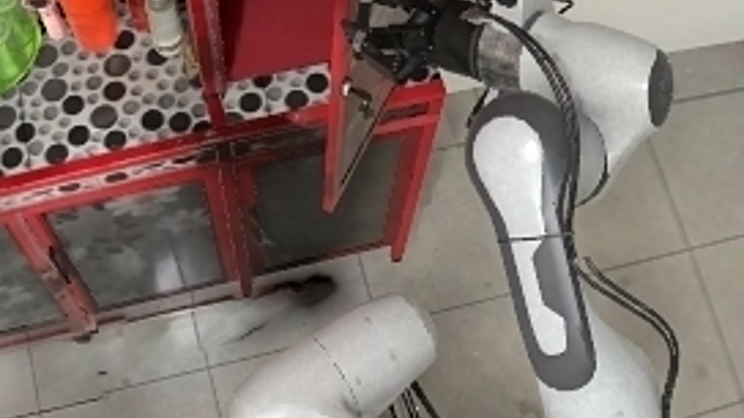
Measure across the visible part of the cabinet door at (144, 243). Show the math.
True size ≈ 34.2 cm
Opposite edges: (55, 265), (229, 224)
Size in pixels = sqrt((229 - 55)^2 + (265 - 224)^2) = 179 px
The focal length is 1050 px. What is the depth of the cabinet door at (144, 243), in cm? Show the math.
Distance from the camera = focal length * true size / size in pixels = 1050 * 34.2 / 179 = 200.6 cm
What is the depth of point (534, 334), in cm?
89.7
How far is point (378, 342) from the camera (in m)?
1.13
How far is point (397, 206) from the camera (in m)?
2.11
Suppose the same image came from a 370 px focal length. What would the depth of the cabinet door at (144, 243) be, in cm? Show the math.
Distance from the camera = focal length * true size / size in pixels = 370 * 34.2 / 179 = 70.7 cm
